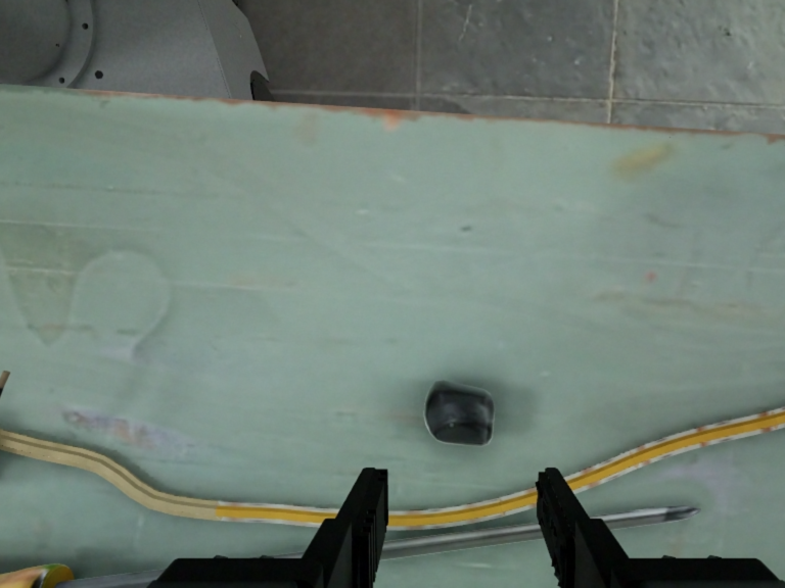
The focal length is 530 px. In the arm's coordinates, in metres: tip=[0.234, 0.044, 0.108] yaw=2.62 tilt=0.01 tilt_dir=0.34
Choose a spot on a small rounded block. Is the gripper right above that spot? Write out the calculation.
Small rounded block: at (471, 427)
Going straight down, the gripper lands at: (458, 439)
Offset right in the picture ≈ 0.005 m
Offset up in the picture ≈ 0.005 m
Picture right, in the arm's axes = (cos(yaw), sin(yaw)) = (cos(2.62), sin(2.62)) = (-0.867, 0.498)
Picture up, in the arm's axes = (-sin(yaw), cos(yaw)) = (-0.498, -0.867)
Move = offset right * picture right + offset up * picture up = 0.005 * (-0.867, 0.498) + 0.005 * (-0.498, -0.867) = (-0.007, -0.002) m
Target = tip + move = (0.234, 0.044) + (-0.007, -0.002) = (0.227, 0.042) m
Distance to move = sqrt((-0.007)^2 + (-0.002)^2) = 0.007 m
Lined up (within 0.02 m)? 0.007 < 0.02, so yes
